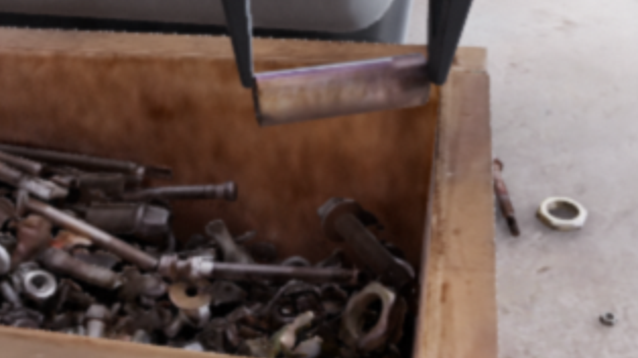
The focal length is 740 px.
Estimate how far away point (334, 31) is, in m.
0.557
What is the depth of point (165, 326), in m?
0.402
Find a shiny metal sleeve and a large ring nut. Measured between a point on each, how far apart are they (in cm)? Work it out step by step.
Shiny metal sleeve: pixel (322, 88), depth ≈ 25.8 cm
Large ring nut: pixel (580, 220), depth ≈ 56.7 cm
Difference in the image plane ≈ 20.7 cm
Depth difference = 56.7 − 25.8 = 30.9 cm
Distance = √(difference in the image plane² + depth difference²) = √(20.7² + 30.9²) = 37.2 cm
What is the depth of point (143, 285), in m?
0.409
